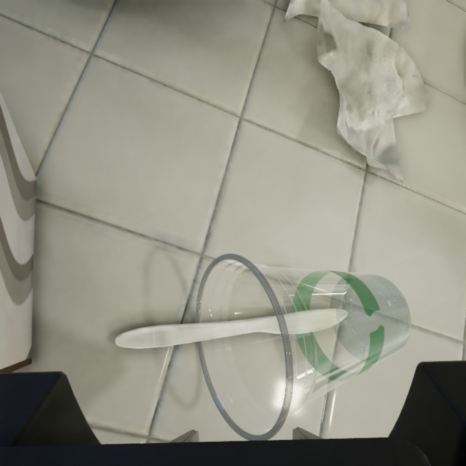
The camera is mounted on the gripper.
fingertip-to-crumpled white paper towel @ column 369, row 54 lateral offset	0.110 metres right
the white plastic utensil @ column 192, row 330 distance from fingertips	0.098 metres
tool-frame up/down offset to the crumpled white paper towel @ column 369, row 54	0.139 metres up
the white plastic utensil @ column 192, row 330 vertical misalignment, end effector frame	0.019 metres down
